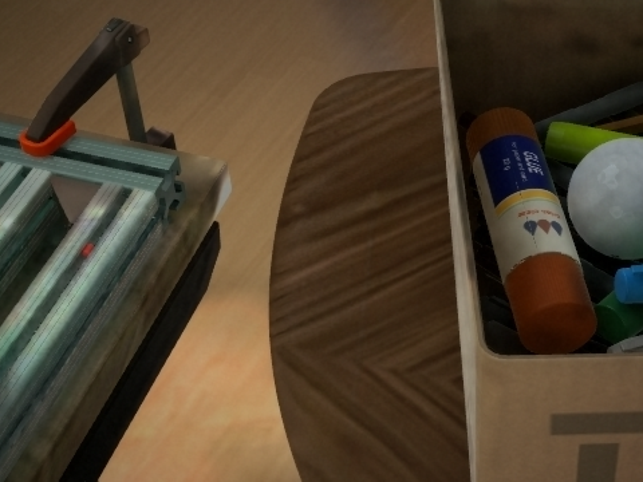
How far back from the lens is the glue stick at (520, 243)? Tell me briefly.
About 40.5 cm.
depth from camera for the spot at (74, 72)
Tell me briefly.
I'd estimate 82.9 cm.
Which is further off, the spot at (70, 162) or the spot at (519, 68)? Tell me briefly.
That's the spot at (70, 162).
What's the range from the camera to the spot at (442, 461)? Tell me briefly.
The camera is 42.1 cm from the spot at (442, 461).
How far back from the lens is the spot at (442, 281)? Tell me briefly.
Roughly 48.3 cm.
Checking: how far is the spot at (113, 34) from my camera right now? Tell me briefly.
About 84.2 cm from the camera.
How far away from the viewer does the spot at (375, 293) sit? Tell me briefly.
Somewhere near 48.2 cm.
What's the 3D distance the spot at (375, 293) to the glue stick at (520, 243)? Tell me briefly.
Approximately 9.1 cm.
